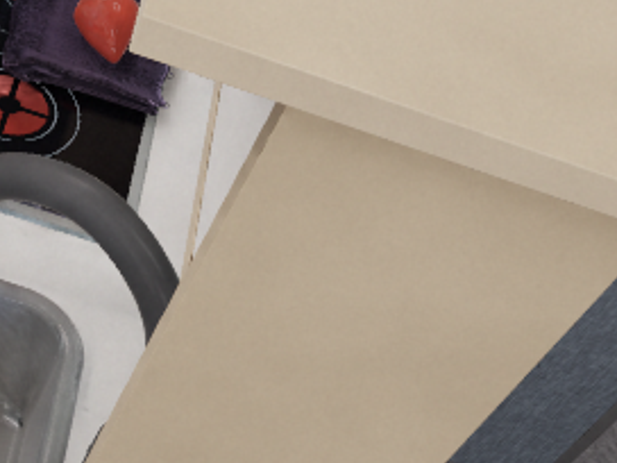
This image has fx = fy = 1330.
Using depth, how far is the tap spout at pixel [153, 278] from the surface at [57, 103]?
About 31.9 cm.
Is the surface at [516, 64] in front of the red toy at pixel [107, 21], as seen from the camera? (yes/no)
Yes.
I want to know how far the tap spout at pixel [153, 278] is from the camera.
About 53.0 cm.
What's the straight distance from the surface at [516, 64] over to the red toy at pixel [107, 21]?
About 59.4 cm.
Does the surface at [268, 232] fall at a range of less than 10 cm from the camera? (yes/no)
No.
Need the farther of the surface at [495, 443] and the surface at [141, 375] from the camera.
The surface at [495, 443].
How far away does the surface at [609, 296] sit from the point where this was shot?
About 138.0 cm.
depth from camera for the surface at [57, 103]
About 81.9 cm.
